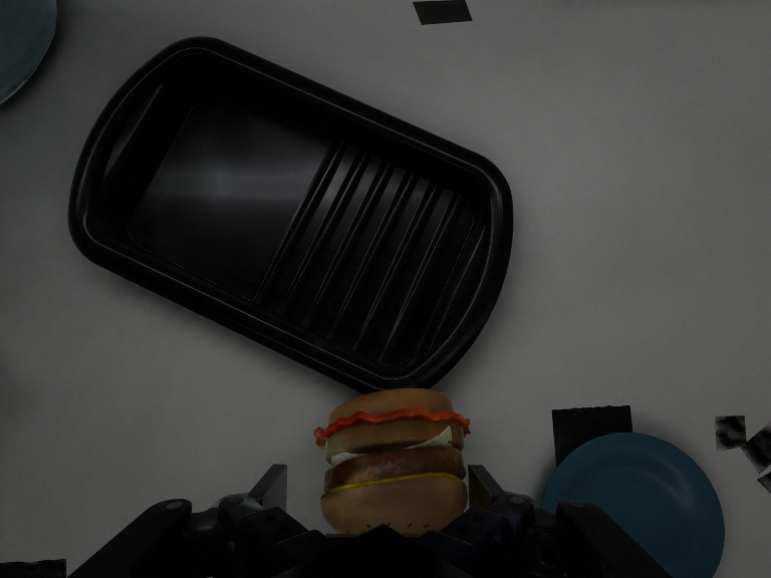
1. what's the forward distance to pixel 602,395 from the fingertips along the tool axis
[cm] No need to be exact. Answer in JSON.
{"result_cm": 4}
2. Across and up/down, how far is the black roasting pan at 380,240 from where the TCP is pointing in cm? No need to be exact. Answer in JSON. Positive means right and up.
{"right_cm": 0, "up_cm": 13}
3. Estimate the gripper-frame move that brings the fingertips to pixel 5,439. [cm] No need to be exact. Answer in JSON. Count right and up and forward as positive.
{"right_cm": -23, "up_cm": 1, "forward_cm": 4}
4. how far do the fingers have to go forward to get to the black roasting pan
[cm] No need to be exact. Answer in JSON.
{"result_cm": 3}
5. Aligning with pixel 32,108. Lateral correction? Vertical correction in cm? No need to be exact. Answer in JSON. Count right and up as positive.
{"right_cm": -24, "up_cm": 23}
